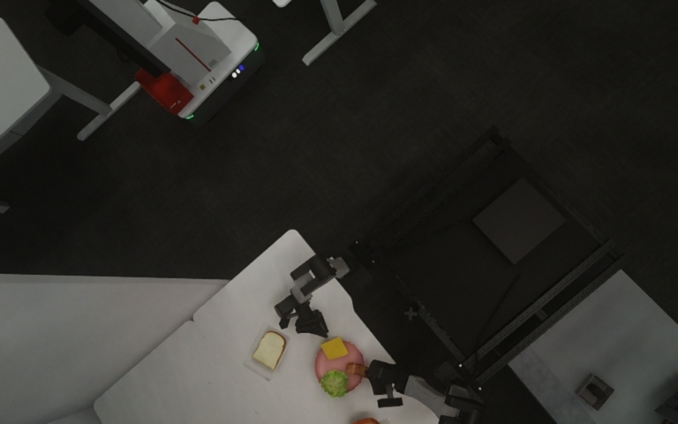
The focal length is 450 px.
Question: Check: the green lettuce leaf near (334,381) nearer than 1 metre to camera?
Answer: no

Question: Tell me the distance from the viewpoint to the red block near (173,97). Report lengths in m. Number only.
Answer: 2.70

Question: Which of these is closer to the viewer: point (283,208) or the yellow cheese slice near (330,347)?
Answer: yellow cheese slice near (330,347)

Question: Measure how far the green lettuce leaf near (334,381) and point (74,18) are from each other. Report lengths in m. Number only.
Answer: 1.90

